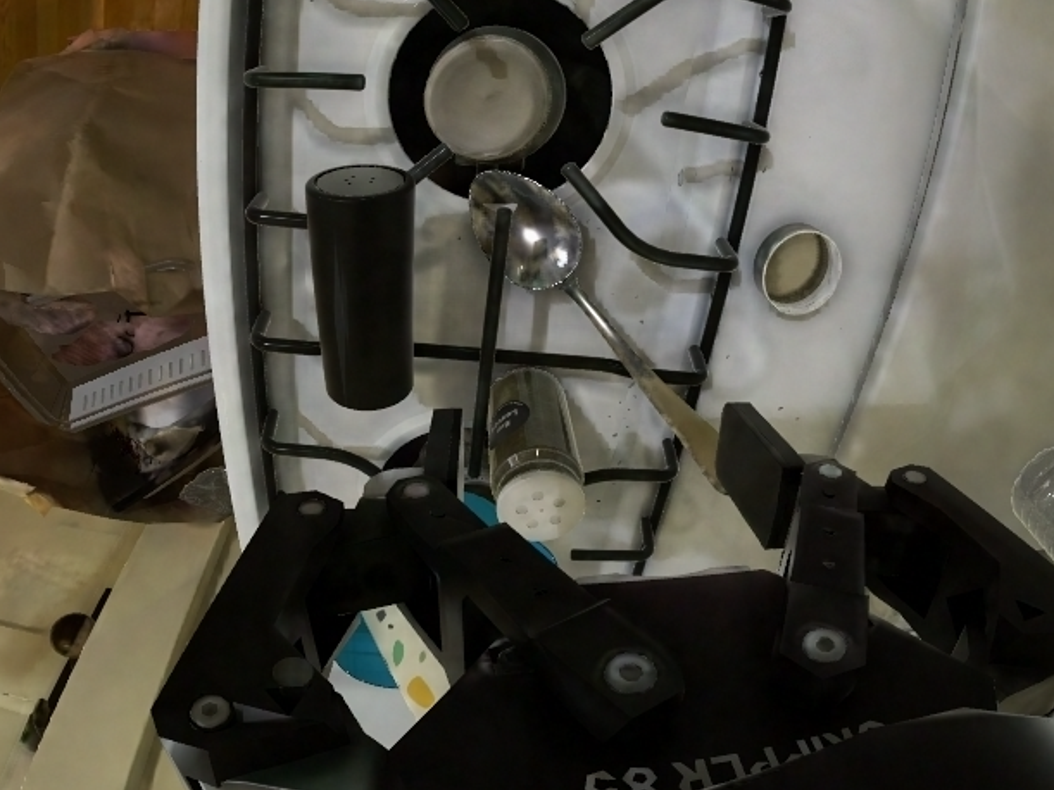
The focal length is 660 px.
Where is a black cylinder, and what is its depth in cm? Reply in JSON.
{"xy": [349, 275], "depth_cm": 22.5}
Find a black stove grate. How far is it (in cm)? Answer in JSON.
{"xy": [644, 4], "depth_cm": 22.1}
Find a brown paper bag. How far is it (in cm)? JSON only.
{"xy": [88, 178], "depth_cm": 38.7}
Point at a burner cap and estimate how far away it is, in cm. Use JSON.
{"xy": [466, 97], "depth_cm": 27.1}
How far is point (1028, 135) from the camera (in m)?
0.26
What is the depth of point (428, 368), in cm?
34.6
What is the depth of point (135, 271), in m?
0.38
